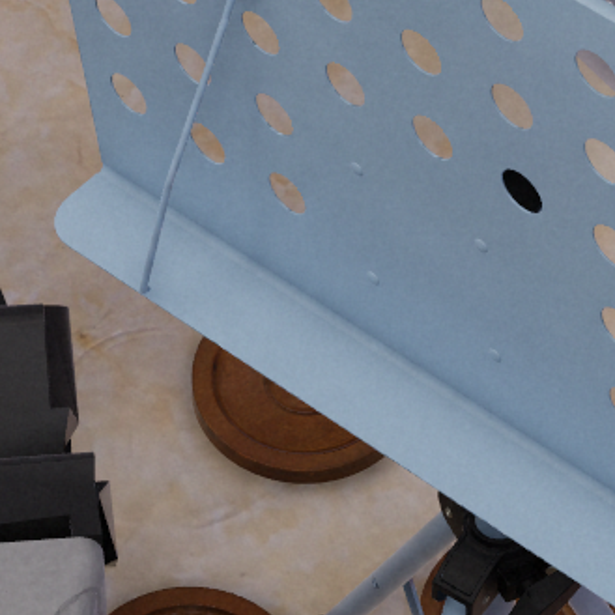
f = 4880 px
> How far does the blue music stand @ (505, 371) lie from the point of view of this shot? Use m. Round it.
1.8 m
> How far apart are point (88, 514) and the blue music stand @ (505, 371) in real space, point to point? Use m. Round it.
0.2 m
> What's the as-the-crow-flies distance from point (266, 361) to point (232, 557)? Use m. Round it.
0.5 m
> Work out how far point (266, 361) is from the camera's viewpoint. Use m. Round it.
1.9 m
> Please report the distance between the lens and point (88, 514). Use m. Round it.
1.9 m
